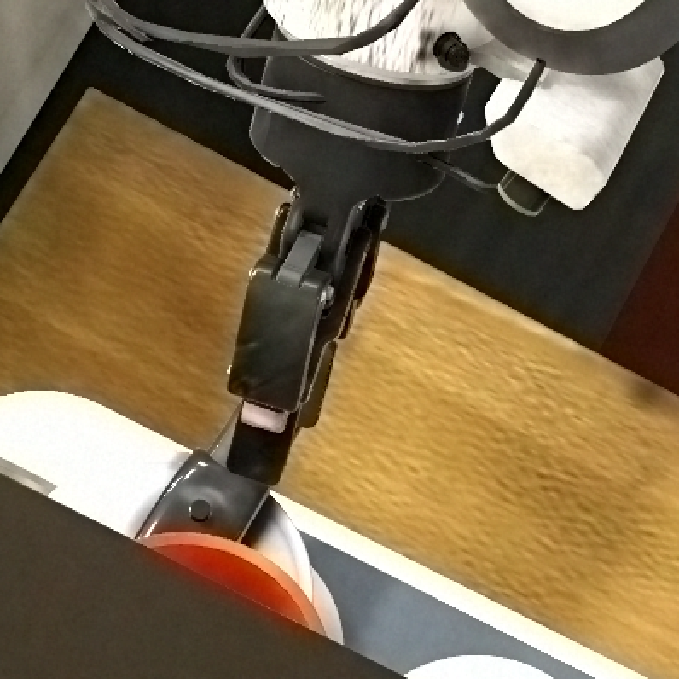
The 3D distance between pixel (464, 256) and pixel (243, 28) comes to 22 centimeters.
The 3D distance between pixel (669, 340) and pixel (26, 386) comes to 55 centimeters.
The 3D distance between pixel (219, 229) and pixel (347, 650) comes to 104 centimeters.
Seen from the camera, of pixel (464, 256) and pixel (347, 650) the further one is pixel (464, 256).
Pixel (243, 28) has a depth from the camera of 310 centimeters.
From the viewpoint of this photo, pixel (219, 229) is 267 centimeters away.
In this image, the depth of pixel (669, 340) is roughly 302 centimeters.
